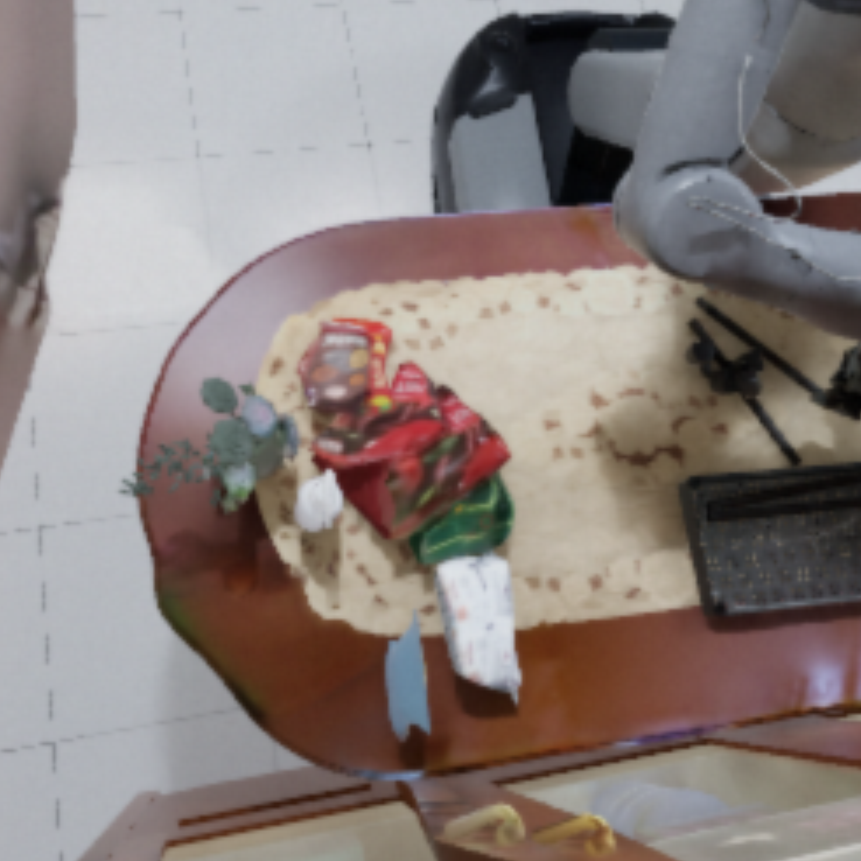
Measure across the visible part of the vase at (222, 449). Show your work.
Real size ~ 10.9 cm
Edges: (196, 482), (265, 399)
Size in pixels = sqrt((265 - 196)**2 + (482 - 399)**2) = 108 px
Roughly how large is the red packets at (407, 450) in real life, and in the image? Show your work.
Real size ~ 17.6 cm
Edges: (351, 503), (461, 400)
Size in pixels = sqrt((461 - 351)**2 + (503 - 400)**2) = 151 px
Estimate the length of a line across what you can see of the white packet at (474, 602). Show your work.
Real size ~ 13.6 cm
Edges: (470, 557), (484, 685)
Size in pixels = sqrt((484 - 470)**2 + (685 - 557)**2) = 129 px
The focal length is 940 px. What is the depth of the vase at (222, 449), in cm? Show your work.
Depth = focal length * real size / size in pixels = 940 * 10.9 / 108 = 94.9 cm
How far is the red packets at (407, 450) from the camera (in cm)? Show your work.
Depth = focal length * real size / size in pixels = 940 * 17.6 / 151 = 109.6 cm
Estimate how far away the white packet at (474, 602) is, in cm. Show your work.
Depth = focal length * real size / size in pixels = 940 * 13.6 / 129 = 99.1 cm
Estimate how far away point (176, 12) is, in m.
2.085
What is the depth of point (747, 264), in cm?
83.8
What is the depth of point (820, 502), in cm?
118.0
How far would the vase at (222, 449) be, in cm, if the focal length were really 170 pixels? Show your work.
Depth = focal length * real size / size in pixels = 170 * 10.9 / 108 = 17.2 cm
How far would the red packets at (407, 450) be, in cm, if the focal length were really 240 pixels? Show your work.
Depth = focal length * real size / size in pixels = 240 * 17.6 / 151 = 28.0 cm
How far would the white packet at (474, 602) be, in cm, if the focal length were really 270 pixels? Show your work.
Depth = focal length * real size / size in pixels = 270 * 13.6 / 129 = 28.5 cm
